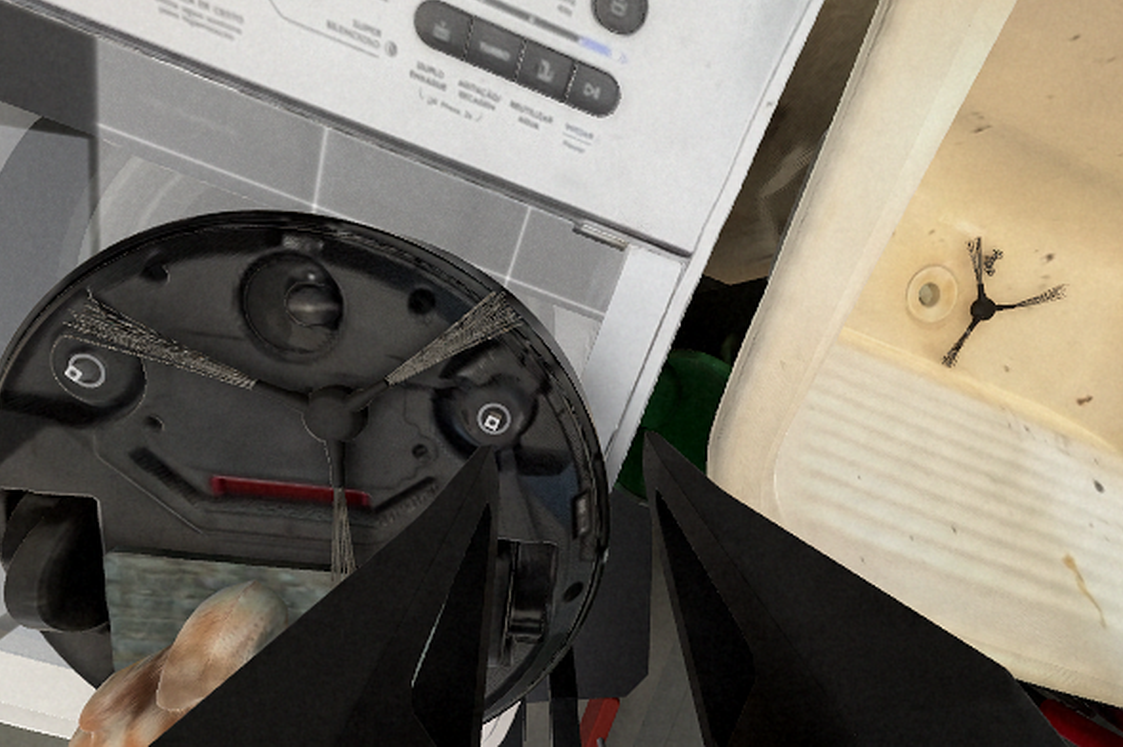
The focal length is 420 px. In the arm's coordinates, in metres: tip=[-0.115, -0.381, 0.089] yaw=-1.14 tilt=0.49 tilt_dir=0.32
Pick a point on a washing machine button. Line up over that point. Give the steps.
Washing machine button: at (595, 94)
Where the gripper would land: (557, 403)
Offset right in the picture: about 0.033 m
Offset up in the picture: about 0.152 m
Picture right, in the arm's axes = (cos(yaw), sin(yaw)) = (cos(-1.14), sin(-1.14)) = (0.418, -0.909)
Picture up, in the arm's axes = (-sin(yaw), cos(yaw)) = (0.909, 0.418)
Move = offset right * picture right + offset up * picture up = 0.033 * (0.418, -0.909) + 0.152 * (0.909, 0.418) = (0.152, 0.034) m
Goal = tip + move = (-0.115, -0.381) + (0.152, 0.034) = (0.037, -0.347) m
Distance to move = sqrt(0.152^2 + 0.034^2) = 0.156 m
Already lined up (within 0.02 m)? 0.156 >= 0.02, so no
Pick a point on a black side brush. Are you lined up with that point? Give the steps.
Black side brush: at (340, 412)
Where the gripper would land: (557, 403)
Offset right in the picture: about -0.090 m
Offset up in the picture: about 0.008 m (as if seen from straight overhead; perspective puts the point's pixel below the landing spot)
Picture right, in the arm's axes = (cos(yaw), sin(yaw)) = (cos(-1.14), sin(-1.14)) = (0.418, -0.909)
Picture up, in the arm's axes = (-sin(yaw), cos(yaw)) = (0.909, 0.418)
Move = offset right * picture right + offset up * picture up = -0.090 * (0.418, -0.909) + 0.008 * (0.909, 0.418) = (-0.030, 0.085) m
Goal = tip + move = (-0.115, -0.381) + (-0.030, 0.085) = (-0.145, -0.296) m
Distance to move = sqrt((-0.030)^2 + 0.085^2) = 0.090 m
Lined up (within 0.02 m)? 0.090 >= 0.02, so no
